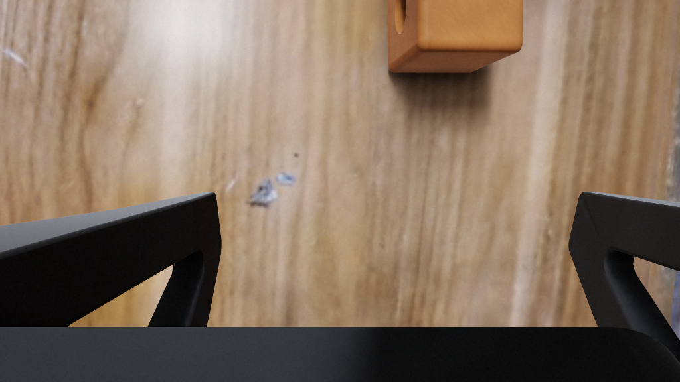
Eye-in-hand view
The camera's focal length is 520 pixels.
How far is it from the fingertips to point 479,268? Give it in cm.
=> 15.8 cm from the fingertips.
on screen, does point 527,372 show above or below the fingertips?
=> Point 527,372 appears below the fingertips in the shot.
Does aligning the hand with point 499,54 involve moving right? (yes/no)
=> yes
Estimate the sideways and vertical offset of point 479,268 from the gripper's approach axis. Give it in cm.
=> It's 5.7 cm to the right and 9.2 cm down in the gripper's frame.
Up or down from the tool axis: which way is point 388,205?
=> In the gripper's frame, the vertical direction toward point 388,205 is down.
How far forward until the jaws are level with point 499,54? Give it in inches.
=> That'd be 4.2 in.
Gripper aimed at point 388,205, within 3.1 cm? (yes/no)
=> no
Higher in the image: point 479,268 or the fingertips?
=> The fingertips are higher in the image.
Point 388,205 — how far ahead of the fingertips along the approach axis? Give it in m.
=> About 0.122 m, forward only.
